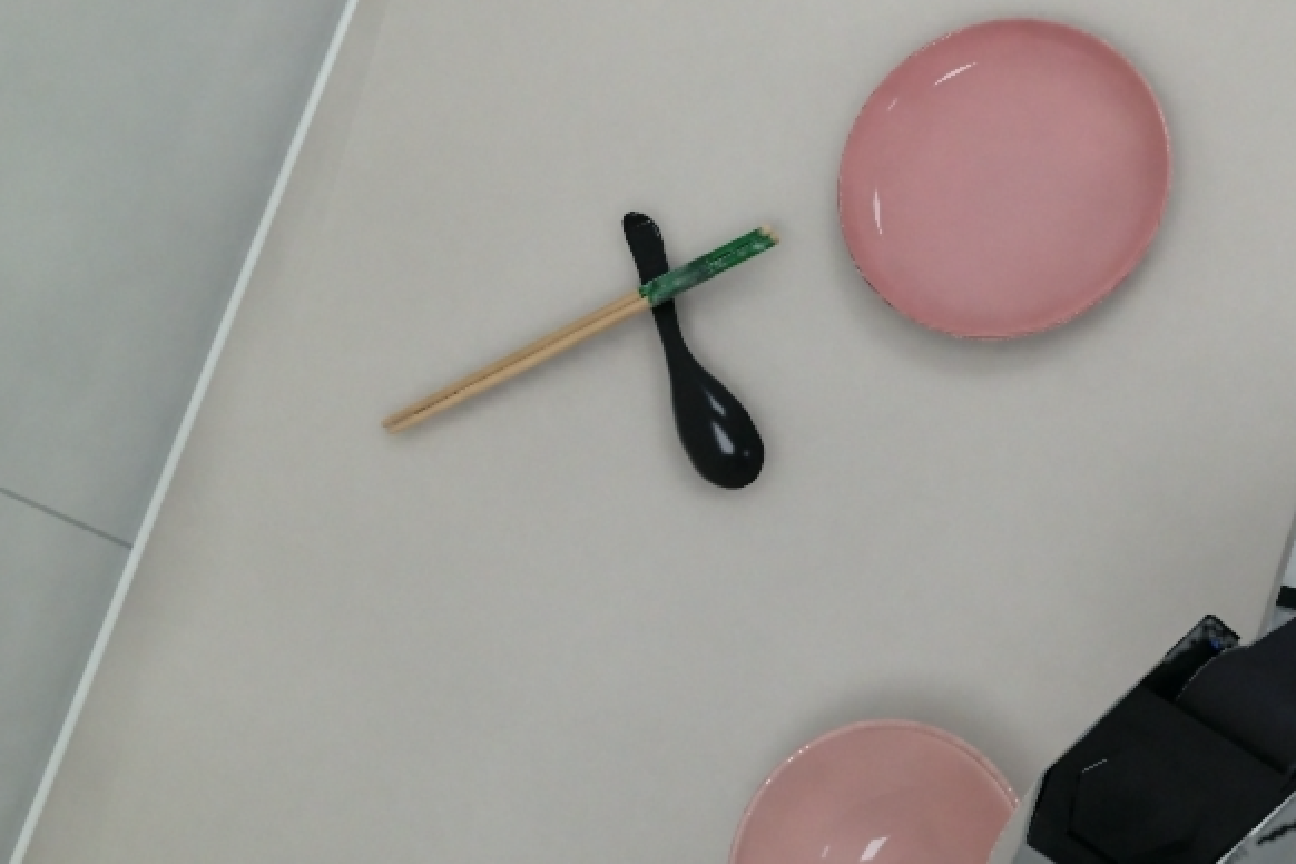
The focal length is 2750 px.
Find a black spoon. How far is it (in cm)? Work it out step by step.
Location: (711, 426)
Edge pixels: (654, 307), (744, 487)
Size in pixels = √((744 − 654)² + (487 − 307)²) = 201 px
Actual size ≈ 10.6 cm
Distance = focal length × actual size / size in pixels = 2750 × 10.6 / 201 = 145.0 cm
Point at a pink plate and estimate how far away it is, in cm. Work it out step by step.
Location: (1003, 185)
Edge pixels: (884, 299), (1125, 57)
Size in pixels = √((1125 − 884)² + (299 − 57)²) = 342 px
Actual size ≈ 17.1 cm
Distance = focal length × actual size / size in pixels = 2750 × 17.1 / 342 = 137.5 cm
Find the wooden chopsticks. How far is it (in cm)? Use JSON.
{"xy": [740, 254], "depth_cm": 139.3}
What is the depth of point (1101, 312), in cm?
135.7
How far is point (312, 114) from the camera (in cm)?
152.5
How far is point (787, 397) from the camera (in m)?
1.39
